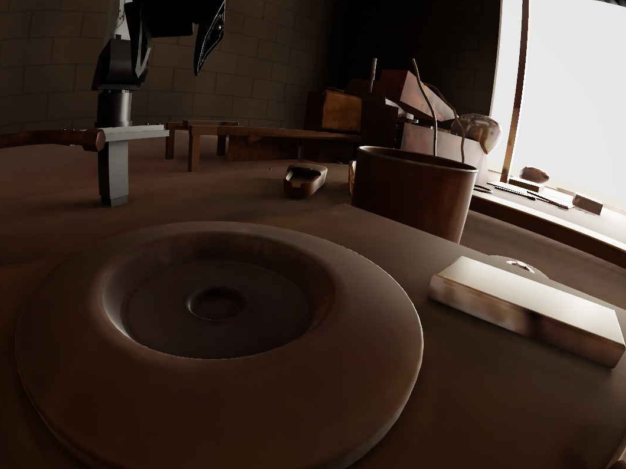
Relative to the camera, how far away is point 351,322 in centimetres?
6.3

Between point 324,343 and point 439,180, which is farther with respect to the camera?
point 439,180

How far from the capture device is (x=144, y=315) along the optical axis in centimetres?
6.5

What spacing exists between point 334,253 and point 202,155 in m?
1.096

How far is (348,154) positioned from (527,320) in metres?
1.201

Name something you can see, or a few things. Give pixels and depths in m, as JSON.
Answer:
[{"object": "round disc", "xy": [162, 407], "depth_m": 0.038}, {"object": "clog", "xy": [300, 177], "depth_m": 0.743}]

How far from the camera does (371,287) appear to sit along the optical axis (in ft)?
0.263

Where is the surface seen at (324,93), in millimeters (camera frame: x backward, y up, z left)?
(-1037, 492, -38)

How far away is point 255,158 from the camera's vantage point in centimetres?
104.1

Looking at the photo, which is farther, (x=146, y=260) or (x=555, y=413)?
(x=146, y=260)

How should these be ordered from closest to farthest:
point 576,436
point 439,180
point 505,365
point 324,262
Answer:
point 576,436 < point 505,365 < point 324,262 < point 439,180

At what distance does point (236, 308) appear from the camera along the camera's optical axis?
0.260ft

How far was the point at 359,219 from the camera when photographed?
169 millimetres

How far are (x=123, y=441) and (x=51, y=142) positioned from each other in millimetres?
189

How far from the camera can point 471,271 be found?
0.097 metres

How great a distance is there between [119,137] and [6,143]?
0.367 m

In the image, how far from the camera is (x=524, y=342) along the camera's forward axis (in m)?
0.074

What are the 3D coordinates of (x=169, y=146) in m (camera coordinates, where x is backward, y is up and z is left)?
(-0.942, 0.286, 0.473)
